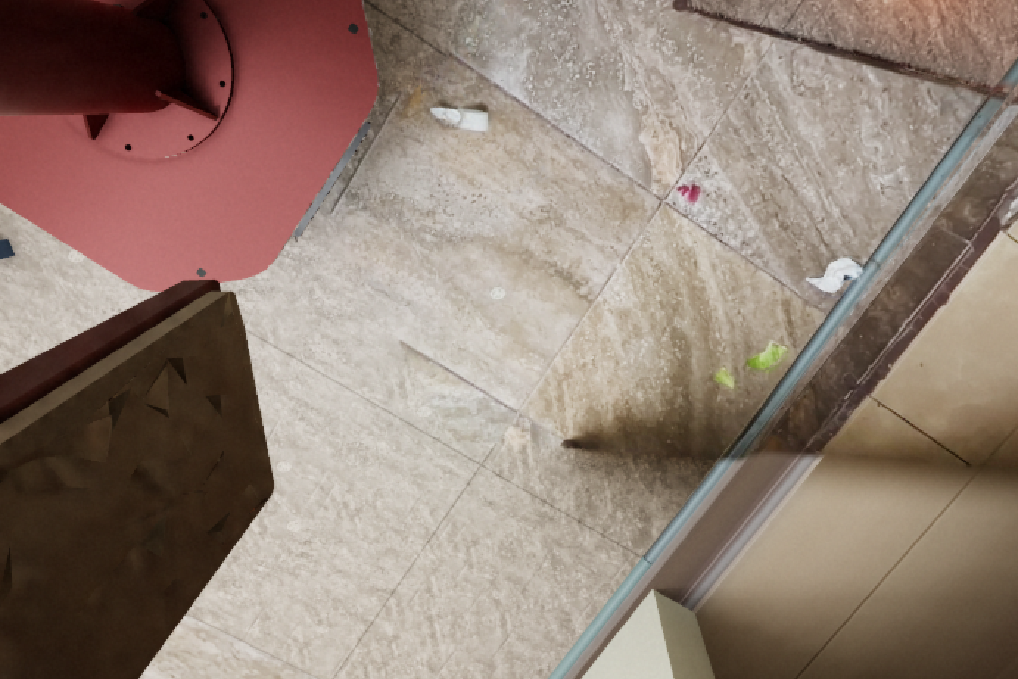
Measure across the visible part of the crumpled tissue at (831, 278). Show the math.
True size ≈ 7.4 cm
Edges: (819, 287), (854, 262)
Size in pixels = √((854 − 819)² + (287 − 262)²) = 43 px
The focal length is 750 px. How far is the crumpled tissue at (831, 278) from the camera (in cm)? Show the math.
Depth = focal length × true size ÷ size in pixels = 750 × 7.4 ÷ 43 = 129.1 cm
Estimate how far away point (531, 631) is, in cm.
155.8
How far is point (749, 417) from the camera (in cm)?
144.0
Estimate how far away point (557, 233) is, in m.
1.33
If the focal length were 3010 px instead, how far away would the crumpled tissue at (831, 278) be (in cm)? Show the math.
Depth = focal length × true size ÷ size in pixels = 3010 × 7.4 ÷ 43 = 518.0 cm
